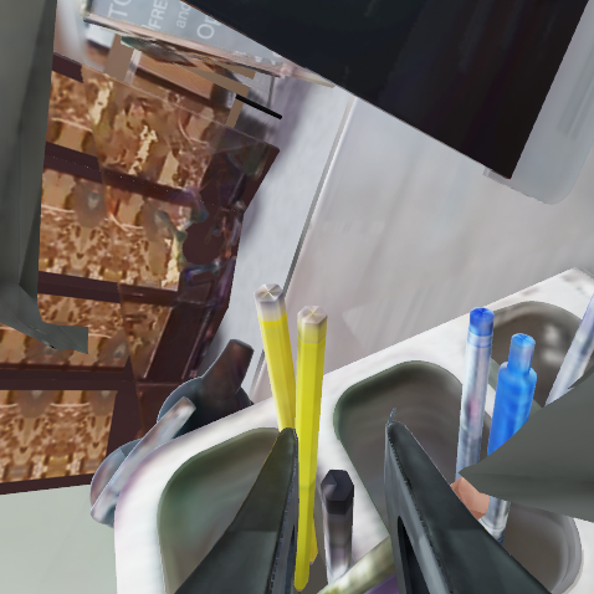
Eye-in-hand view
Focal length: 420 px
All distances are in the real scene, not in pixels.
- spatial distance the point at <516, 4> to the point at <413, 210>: 205 millimetres.
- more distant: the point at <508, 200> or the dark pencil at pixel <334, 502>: The point at <508, 200>.
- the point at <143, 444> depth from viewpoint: 270 millimetres.
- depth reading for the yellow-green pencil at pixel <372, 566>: 113 millimetres.
